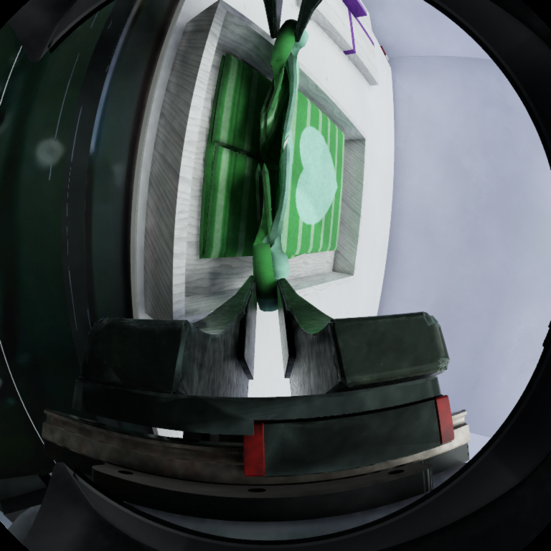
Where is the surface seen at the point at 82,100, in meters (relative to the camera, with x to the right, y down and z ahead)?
(-0.107, -0.097, 0.088)

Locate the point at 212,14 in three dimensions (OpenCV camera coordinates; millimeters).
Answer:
(-41, -169, 99)

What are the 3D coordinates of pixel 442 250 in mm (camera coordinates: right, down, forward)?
(484, -72, 627)

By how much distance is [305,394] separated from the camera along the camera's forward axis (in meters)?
0.071

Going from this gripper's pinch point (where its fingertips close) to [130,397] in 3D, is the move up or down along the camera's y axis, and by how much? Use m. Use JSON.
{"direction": "down", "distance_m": 0.019}

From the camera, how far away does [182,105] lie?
115mm

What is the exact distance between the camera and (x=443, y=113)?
1.798 feet

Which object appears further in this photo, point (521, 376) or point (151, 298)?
point (521, 376)

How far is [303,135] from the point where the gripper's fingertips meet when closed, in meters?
0.157

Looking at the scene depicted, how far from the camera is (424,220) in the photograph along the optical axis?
0.649m

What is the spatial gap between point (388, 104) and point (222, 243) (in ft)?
2.319

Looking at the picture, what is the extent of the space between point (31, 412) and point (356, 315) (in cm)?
56.6

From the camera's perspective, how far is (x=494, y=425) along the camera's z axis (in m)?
0.515

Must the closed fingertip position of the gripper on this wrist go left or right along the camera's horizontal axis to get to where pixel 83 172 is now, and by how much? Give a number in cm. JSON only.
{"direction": "left", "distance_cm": 9.9}

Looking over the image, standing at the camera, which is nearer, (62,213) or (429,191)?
(62,213)

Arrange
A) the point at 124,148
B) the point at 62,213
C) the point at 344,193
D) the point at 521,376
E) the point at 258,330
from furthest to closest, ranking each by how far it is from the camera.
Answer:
the point at 521,376, the point at 344,193, the point at 258,330, the point at 124,148, the point at 62,213

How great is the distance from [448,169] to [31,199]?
2.771 ft

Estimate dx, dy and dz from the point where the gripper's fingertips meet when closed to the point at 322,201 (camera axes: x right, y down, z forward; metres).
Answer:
(0.059, -0.082, 0.130)

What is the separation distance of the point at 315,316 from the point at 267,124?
5.24 inches

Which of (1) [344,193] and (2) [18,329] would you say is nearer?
(2) [18,329]

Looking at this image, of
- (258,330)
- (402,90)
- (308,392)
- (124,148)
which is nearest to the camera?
(308,392)

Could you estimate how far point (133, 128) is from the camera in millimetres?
131

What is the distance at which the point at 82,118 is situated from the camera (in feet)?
0.302

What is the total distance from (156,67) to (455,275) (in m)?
0.788

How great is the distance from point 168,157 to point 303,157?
0.141 metres

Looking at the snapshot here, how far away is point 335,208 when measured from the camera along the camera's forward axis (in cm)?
31.1

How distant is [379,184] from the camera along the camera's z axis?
1.797 ft
